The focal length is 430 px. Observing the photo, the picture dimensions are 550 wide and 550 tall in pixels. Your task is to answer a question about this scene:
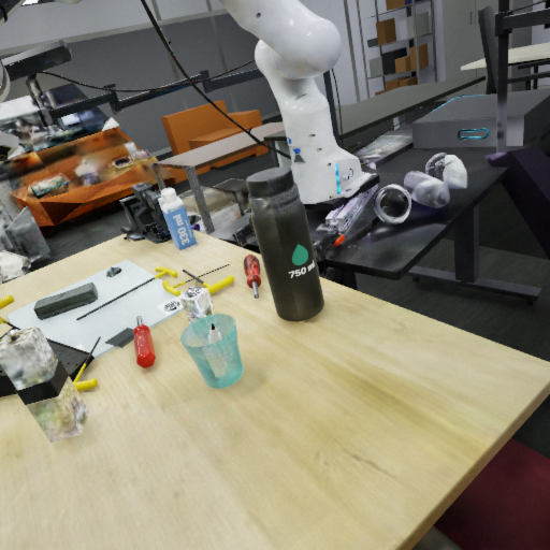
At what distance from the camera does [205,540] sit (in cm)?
39.9

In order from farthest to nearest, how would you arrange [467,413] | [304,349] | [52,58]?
[52,58] → [304,349] → [467,413]

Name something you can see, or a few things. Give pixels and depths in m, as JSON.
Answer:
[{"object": "dark grey eraser", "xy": [68, 302], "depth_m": 0.918}, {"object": "black bottle", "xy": [284, 217], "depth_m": 0.605}, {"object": "red screwdriver", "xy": [144, 341], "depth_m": 0.689}, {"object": "tall rectangular block", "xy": [55, 387], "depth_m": 0.535}, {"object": "teal cup", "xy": [219, 374], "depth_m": 0.567}]

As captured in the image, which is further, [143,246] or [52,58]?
[143,246]

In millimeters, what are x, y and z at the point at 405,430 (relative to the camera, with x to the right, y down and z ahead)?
(140, 166, 456)

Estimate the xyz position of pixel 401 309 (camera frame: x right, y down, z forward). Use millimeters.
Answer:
(193, 53, 651)

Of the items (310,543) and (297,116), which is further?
(297,116)

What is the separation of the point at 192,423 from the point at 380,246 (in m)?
0.554

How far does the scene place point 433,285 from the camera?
2.069 m

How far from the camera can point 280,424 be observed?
50.3cm

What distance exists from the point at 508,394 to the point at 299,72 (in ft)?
2.379

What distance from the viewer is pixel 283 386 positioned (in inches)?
22.11

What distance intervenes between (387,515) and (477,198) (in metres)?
0.843

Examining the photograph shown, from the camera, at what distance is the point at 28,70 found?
2.906 feet

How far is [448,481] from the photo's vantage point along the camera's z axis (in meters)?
0.395

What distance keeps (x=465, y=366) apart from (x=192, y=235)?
2.539ft

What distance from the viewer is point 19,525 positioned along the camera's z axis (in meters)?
0.462

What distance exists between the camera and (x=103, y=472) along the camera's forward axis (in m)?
0.502
